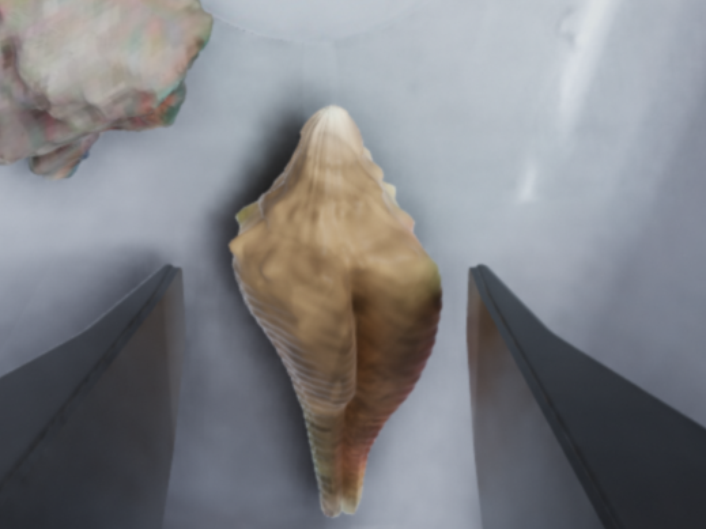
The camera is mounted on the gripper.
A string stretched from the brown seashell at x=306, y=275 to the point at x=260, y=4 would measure 1.7 inches.
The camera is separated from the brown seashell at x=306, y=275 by 5.1 inches.
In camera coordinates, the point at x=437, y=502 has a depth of 7.3 inches.
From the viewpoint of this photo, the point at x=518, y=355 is 4.2 inches away.
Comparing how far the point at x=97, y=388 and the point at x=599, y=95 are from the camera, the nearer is the point at x=97, y=388.
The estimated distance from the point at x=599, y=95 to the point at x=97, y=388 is 3.9 inches.
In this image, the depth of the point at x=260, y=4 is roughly 5.5 inches.
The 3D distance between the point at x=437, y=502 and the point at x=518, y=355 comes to 3.5 inches.
